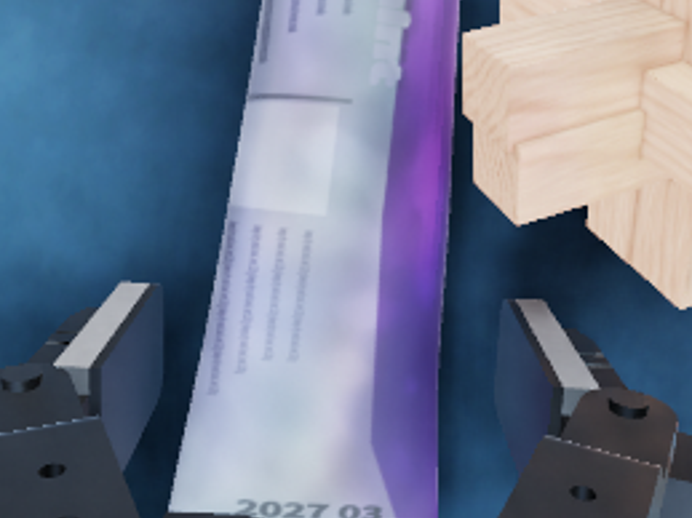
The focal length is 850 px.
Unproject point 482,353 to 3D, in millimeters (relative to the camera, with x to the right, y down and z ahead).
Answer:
(26, 17, 167)

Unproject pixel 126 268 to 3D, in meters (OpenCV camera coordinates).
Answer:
(-0.043, 0.001, 0.167)

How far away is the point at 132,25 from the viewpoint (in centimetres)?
16.6

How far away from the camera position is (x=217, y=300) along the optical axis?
149 millimetres

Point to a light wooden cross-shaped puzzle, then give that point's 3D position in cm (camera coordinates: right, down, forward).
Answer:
(647, 65), at (4.4, -2.8, 11.9)

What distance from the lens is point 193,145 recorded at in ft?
0.546

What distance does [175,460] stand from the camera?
167 mm

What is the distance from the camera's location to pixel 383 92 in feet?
0.451

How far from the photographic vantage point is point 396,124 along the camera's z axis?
13.9 centimetres

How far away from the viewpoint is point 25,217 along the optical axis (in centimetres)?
16.6

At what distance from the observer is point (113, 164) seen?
16.6cm
